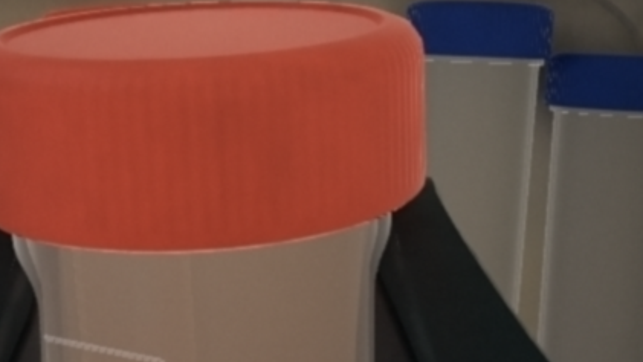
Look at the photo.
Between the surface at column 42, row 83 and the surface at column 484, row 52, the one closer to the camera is the surface at column 42, row 83.
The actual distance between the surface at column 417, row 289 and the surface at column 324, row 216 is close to 1.1 centimetres.
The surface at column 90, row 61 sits 7.7 centimetres from the camera.
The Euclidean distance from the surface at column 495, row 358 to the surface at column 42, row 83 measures 3.5 centimetres.
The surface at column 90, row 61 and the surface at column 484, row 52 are 21.0 centimetres apart.
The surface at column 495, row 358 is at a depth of 8.0 centimetres.
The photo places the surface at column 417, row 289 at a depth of 8.6 centimetres.
